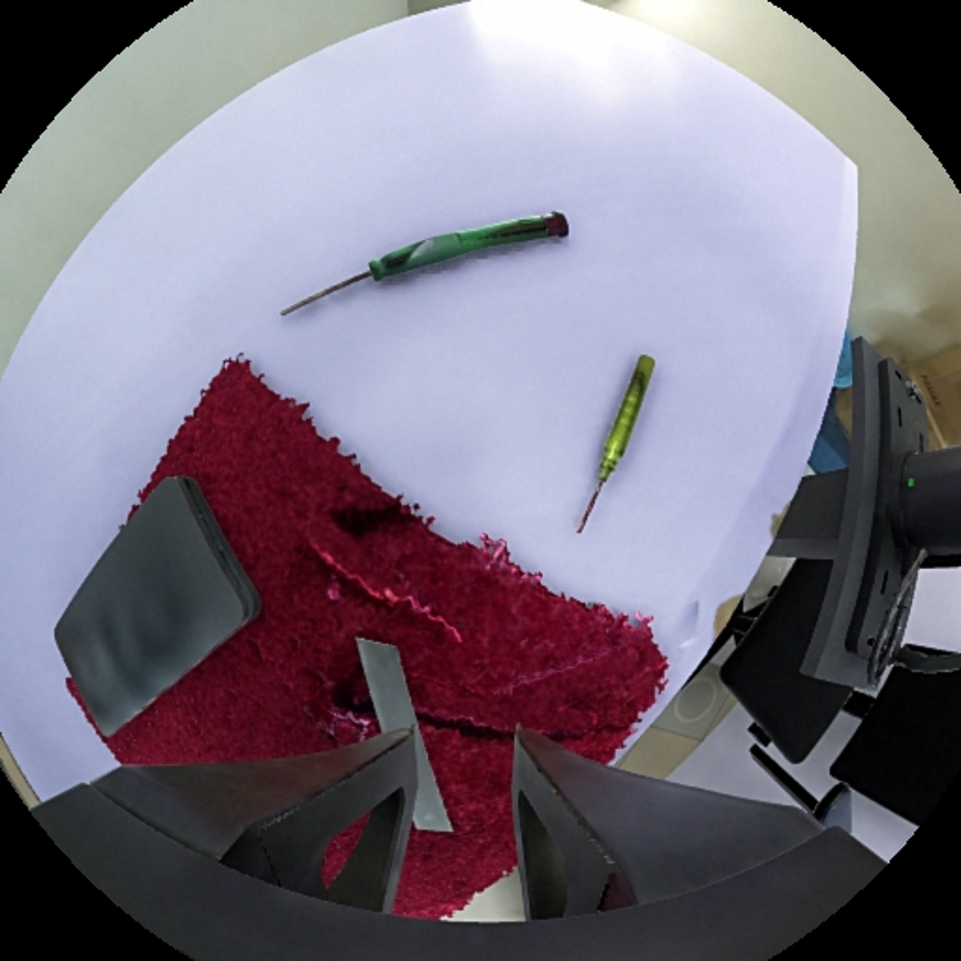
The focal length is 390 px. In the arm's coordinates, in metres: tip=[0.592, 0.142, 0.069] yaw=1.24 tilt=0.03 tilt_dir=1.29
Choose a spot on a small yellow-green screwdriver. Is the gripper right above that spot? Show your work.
Small yellow-green screwdriver: pixel (616, 434)
Spot straight below the gripper: (466, 673)
Offset right in the image: about 0.060 m
Offset up in the image: about 0.094 m
Image right, in the arm's axes = (cos(yaw), sin(yaw)) = (cos(1.24), sin(1.24)) = (0.325, 0.946)
Image up, in the arm's axes = (-sin(yaw), cos(yaw)) = (-0.946, 0.325)
Move = offset right * image right + offset up * image up = 0.060 * (0.325, 0.946) + 0.094 * (-0.946, 0.325) = (-0.069, 0.087) m
New position = tip + move = (0.592, 0.142) + (-0.069, 0.087) = (0.523, 0.229) m
Distance to move = sqrt((-0.069)^2 + 0.087^2) = 0.111 m
Lined up (within 0.02 m)? 0.111 >= 0.02, so no
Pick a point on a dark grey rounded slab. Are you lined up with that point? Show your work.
Dark grey rounded slab: pixel (147, 618)
Spot straight below the gripper: (466, 673)
Offset right in the image: about -0.145 m
Offset up in the image: about 0.012 m
Image right, in the arm's axes = (cos(yaw), sin(yaw)) = (cos(1.24), sin(1.24)) = (0.325, 0.946)
Image up, in the arm's axes = (-sin(yaw), cos(yaw)) = (-0.946, 0.325)
Move = offset right * image right + offset up * image up = -0.145 * (0.325, 0.946) + 0.012 * (-0.946, 0.325) = (-0.058, -0.133) m
New position = tip + move = (0.592, 0.142) + (-0.058, -0.133) = (0.534, 0.009) m
Distance to move = sqrt((-0.058)^2 + (-0.133)^2) = 0.145 m
Lined up (within 0.02 m)? 0.145 >= 0.02, so no
